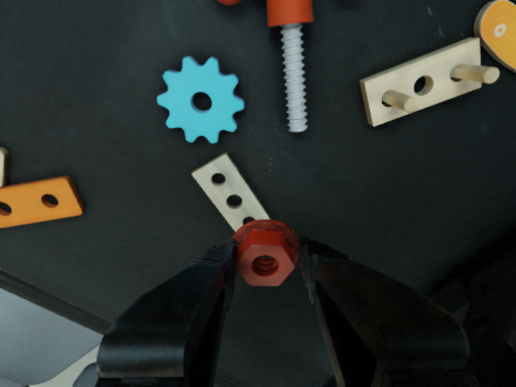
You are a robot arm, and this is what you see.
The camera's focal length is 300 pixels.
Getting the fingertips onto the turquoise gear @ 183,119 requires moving 2.0 in to the left, 1.6 in up and 3.1 in forward.
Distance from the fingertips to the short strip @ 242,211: 3.5 in.
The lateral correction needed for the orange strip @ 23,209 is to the left.
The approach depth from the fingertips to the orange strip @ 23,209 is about 3.1 in.
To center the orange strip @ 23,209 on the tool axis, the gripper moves 7.0 in to the left and 1.0 in down.
